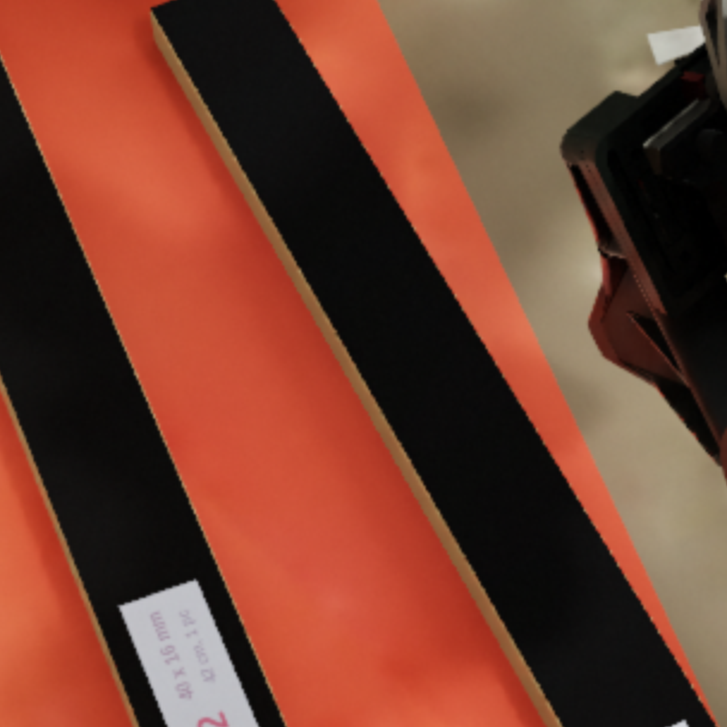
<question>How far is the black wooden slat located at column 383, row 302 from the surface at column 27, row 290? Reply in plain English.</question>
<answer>0.113 meters or so.</answer>
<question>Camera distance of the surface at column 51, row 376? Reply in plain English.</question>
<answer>The depth is 1.007 meters.</answer>
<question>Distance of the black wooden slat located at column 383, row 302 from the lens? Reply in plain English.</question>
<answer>Somewhere near 1.017 meters.</answer>
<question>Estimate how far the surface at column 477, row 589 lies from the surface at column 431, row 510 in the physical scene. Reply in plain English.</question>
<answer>roughly 0.032 meters</answer>
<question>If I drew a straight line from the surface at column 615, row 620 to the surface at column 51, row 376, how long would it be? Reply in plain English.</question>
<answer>Looks like 0.195 meters.</answer>
